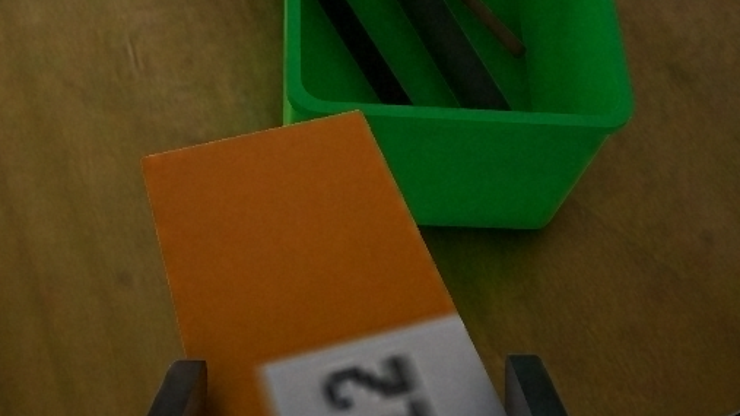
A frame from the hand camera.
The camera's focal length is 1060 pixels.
[request] Is the dark rod at column 388, row 91 nearer than 67 cm to the camera or not?
A: Yes
B: No
[reply] A
[request] Estimate the distance from the camera to the thin reddish rod at column 517, row 53.
A: 189.7 cm
B: 87.9 cm
C: 40.7 cm
[reply] C
[request] Please tell me the depth of the spot at pixel column 353, row 34 as seen from the camera.
A: 80.4 cm
B: 39.4 cm
[reply] B
